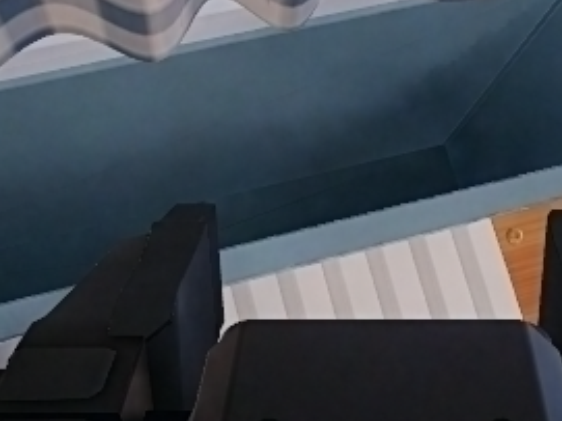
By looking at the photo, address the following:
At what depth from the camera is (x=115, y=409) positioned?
110mm

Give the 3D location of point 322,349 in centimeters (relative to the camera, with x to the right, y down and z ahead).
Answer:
(0.3, 1.1, 7.9)

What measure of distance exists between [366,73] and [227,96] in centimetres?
3.9

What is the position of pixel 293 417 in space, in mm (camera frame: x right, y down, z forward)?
(1, 14, 72)

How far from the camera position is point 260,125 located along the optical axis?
296 mm

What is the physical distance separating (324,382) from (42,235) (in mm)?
284

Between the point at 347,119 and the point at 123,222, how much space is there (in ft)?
0.30

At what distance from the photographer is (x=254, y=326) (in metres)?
0.08

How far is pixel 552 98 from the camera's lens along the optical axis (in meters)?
0.28

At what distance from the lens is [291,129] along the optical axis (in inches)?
12.07

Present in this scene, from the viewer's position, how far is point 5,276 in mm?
347

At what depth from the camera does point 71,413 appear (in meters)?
0.11

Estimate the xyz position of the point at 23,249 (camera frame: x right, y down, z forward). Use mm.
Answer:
(-85, 13, 350)

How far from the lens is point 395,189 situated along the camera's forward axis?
0.36 metres

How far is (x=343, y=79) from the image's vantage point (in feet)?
0.91
